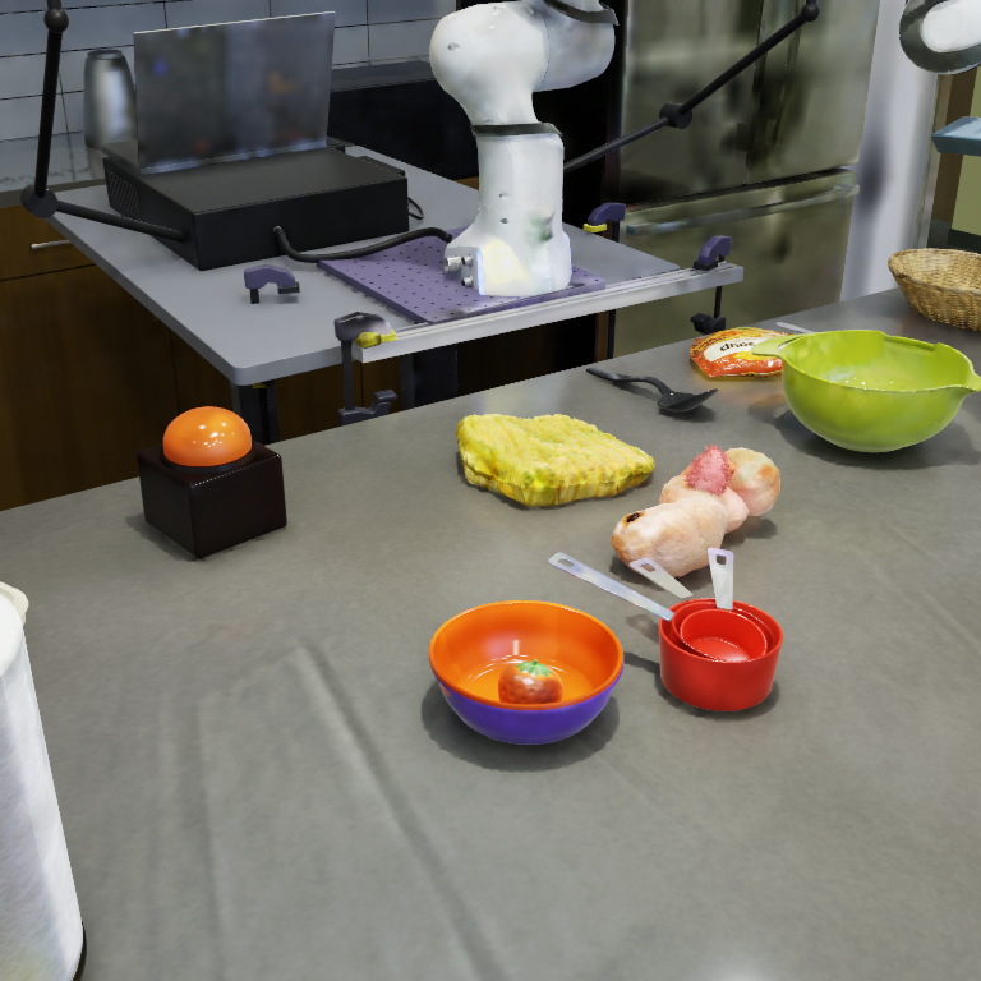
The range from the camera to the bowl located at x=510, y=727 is 857 mm.
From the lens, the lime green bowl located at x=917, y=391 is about 1216 mm away.
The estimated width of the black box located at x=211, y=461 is 142 mm.
